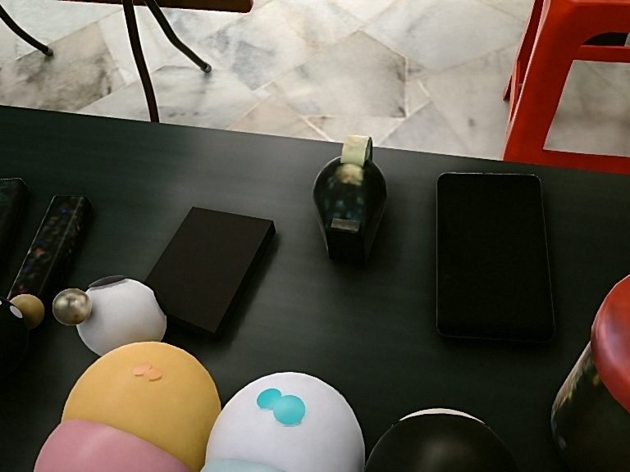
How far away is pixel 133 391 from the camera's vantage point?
16.48 inches

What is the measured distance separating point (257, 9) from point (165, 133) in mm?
1220

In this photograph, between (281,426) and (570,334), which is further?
(570,334)

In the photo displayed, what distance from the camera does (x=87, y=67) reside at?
5.747 ft

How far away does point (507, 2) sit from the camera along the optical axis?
5.647 ft

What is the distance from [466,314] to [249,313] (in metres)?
0.190

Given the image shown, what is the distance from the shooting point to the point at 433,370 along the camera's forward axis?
0.526m

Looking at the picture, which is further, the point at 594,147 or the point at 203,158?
the point at 594,147

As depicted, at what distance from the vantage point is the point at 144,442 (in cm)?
40.9

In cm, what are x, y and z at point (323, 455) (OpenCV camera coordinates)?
(0.5, 13.5, 39.2)

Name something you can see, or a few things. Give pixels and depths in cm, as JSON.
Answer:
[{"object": "speckled black bar", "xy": [57, 247], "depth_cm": 61.9}, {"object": "dark tape dispenser", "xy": [336, 186], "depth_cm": 57.6}, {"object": "flat black block", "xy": [212, 242], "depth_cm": 60.5}, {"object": "thin black slab", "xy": [489, 247], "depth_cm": 56.2}]

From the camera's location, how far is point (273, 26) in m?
1.769

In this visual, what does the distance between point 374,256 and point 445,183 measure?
0.100 m

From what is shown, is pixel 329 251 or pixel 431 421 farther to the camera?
pixel 329 251

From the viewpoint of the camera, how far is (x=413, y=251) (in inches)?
23.49

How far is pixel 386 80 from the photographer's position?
5.217ft

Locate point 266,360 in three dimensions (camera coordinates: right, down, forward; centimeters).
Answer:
(-4.2, 10.7, 54.8)

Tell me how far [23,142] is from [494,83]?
1140 mm
